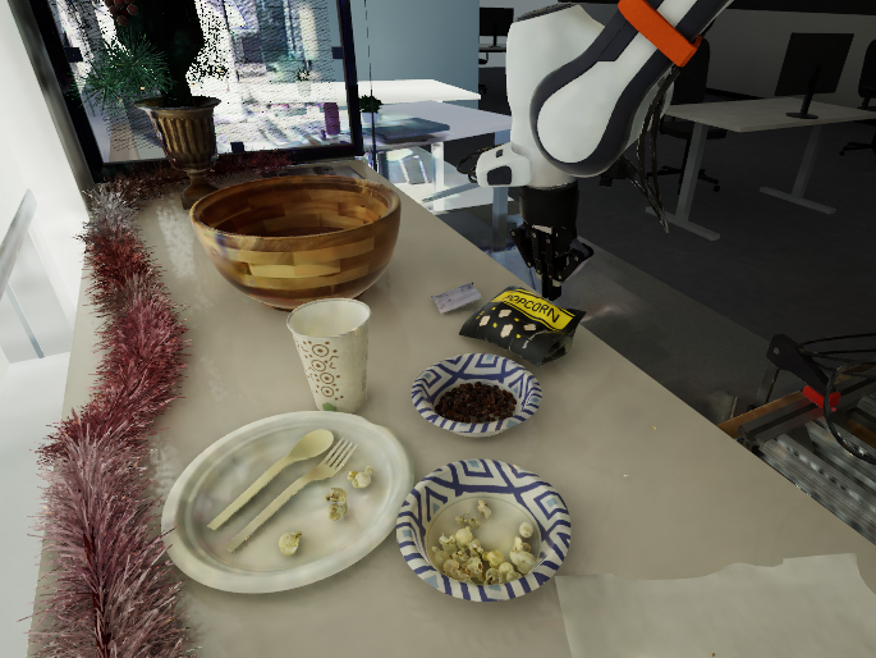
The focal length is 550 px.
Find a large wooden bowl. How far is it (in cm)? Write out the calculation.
Position in the image: (302, 263)
Edges: (209, 258), (400, 221)
Span in pixels = sqrt((400 - 209)**2 + (258 - 221)**2) = 195 px
True span ~ 26.6 cm
Distance from the camera = focal length * true span / span in pixels = 550 * 26.6 / 195 = 75.0 cm
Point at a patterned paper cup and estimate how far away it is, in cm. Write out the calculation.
Position in the image: (334, 347)
Edges: (299, 353), (368, 356)
Span in pixels = sqrt((368 - 299)**2 + (356 - 353)**2) = 69 px
True span ~ 7.3 cm
Distance from the camera = focal length * true span / span in pixels = 550 * 7.3 / 69 = 58.2 cm
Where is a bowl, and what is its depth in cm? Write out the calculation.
Position in the image: (445, 374)
Edges: (411, 394), (541, 394)
Span in pixels = 541 - 411 = 130 px
True span ~ 14.7 cm
Distance from the camera = focal length * true span / span in pixels = 550 * 14.7 / 130 = 62.2 cm
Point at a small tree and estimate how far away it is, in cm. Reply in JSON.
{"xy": [155, 24], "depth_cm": 100.5}
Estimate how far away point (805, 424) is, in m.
0.697
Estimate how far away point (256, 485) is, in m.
0.525
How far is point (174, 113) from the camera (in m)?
1.088
